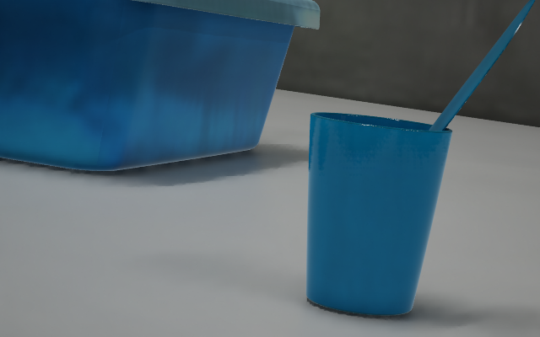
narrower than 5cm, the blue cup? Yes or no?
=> Yes
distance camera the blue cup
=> About 34cm
